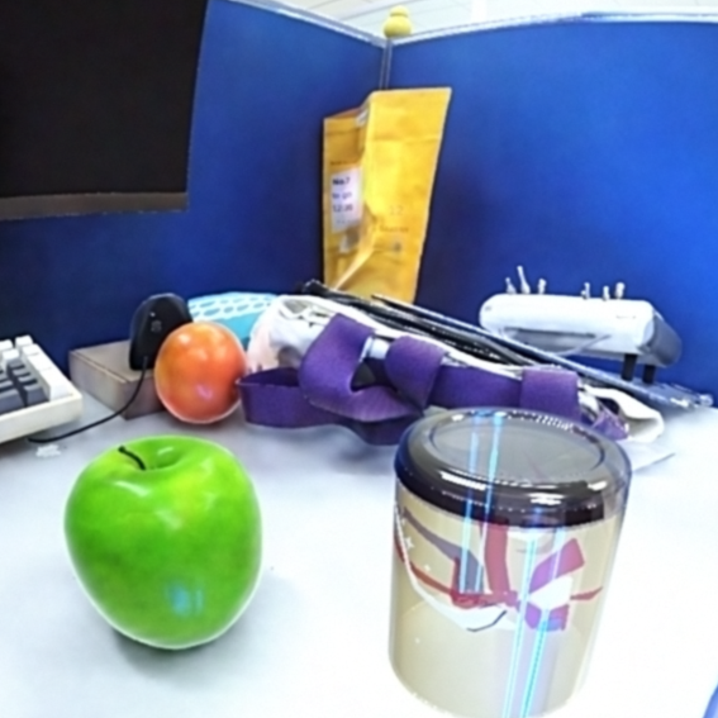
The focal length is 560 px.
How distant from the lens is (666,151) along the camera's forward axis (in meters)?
0.509

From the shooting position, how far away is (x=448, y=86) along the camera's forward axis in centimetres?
69.5

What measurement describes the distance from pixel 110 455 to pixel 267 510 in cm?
12.2

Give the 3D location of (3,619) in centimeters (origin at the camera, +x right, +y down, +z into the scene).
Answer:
(-16.2, 10.4, 19.4)

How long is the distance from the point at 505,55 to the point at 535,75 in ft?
0.178

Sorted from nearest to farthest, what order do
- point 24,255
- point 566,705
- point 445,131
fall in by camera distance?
1. point 566,705
2. point 24,255
3. point 445,131

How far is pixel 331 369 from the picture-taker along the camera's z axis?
0.363 metres

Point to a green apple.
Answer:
(146, 546)

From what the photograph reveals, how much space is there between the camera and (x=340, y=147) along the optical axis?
694 millimetres

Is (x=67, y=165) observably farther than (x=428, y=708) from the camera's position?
Yes

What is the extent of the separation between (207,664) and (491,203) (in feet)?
2.039

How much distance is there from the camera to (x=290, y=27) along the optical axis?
0.642 m

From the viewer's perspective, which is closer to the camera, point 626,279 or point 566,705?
point 566,705

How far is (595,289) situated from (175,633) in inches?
22.18

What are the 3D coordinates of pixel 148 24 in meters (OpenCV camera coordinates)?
(-0.189, -0.280, 0.398)

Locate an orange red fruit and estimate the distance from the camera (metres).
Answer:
[212,356], 0.405 metres

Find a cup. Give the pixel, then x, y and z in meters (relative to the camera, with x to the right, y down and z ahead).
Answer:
[547, 489], at (0.048, 0.033, 0.135)

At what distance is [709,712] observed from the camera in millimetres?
326

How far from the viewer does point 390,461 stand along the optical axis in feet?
1.212

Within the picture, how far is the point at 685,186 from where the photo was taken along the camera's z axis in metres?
0.500
